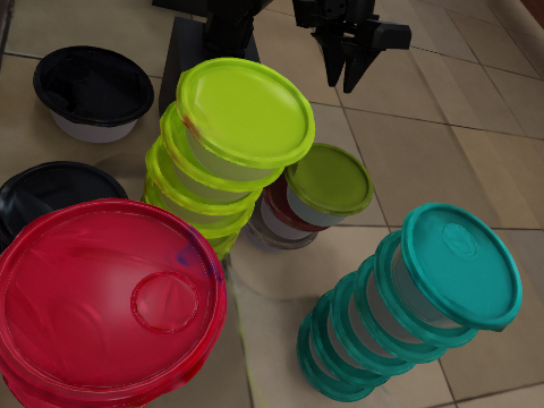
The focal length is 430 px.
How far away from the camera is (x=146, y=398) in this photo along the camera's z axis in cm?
25.8

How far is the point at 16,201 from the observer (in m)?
0.484

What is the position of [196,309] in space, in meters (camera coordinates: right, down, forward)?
(-0.052, 0.073, 0.299)

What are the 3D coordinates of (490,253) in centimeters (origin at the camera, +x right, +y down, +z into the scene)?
(24.0, 5.4, 45.8)

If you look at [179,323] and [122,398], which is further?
[179,323]

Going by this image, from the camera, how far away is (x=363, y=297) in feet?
1.638

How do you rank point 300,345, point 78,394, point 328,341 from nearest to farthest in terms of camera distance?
point 78,394 < point 328,341 < point 300,345

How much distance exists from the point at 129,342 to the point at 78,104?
0.547 meters

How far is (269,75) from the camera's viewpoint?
0.476 m

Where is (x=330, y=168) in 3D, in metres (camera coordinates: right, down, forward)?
(0.092, -0.056, 0.666)

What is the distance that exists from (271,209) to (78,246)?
0.386 m

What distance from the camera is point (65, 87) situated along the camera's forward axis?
2.359ft

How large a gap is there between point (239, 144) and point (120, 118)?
0.382 metres

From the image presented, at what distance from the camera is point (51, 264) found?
0.941ft

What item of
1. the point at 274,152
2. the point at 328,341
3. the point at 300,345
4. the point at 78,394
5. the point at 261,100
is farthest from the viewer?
the point at 300,345

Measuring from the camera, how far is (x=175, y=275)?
309mm

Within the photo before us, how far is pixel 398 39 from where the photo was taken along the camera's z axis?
1.675ft

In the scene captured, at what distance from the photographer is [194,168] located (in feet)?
1.450

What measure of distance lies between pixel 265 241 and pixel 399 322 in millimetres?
310

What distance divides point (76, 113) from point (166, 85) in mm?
168

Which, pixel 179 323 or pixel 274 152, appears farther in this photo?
pixel 274 152

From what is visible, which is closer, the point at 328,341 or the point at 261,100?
the point at 261,100

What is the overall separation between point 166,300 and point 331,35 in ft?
1.511
